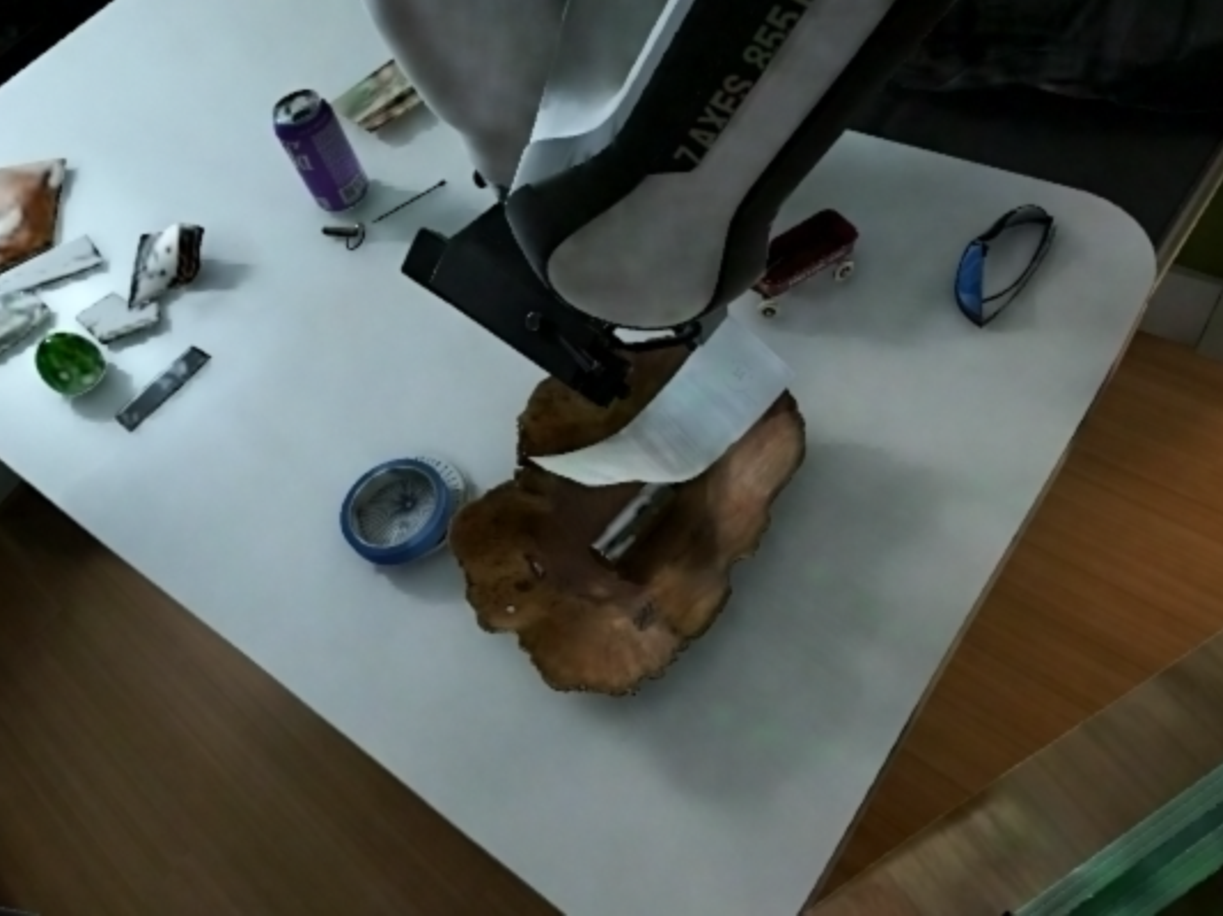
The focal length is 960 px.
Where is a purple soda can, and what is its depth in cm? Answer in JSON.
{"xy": [297, 132], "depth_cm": 99.8}
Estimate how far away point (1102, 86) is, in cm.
113.2
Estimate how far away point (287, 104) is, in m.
1.014
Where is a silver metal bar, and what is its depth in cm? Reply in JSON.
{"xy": [629, 531], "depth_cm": 74.0}
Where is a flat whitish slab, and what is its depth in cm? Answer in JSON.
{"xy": [104, 317], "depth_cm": 106.7}
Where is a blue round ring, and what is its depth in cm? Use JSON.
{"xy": [425, 474], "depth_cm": 82.7}
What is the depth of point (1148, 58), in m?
1.091
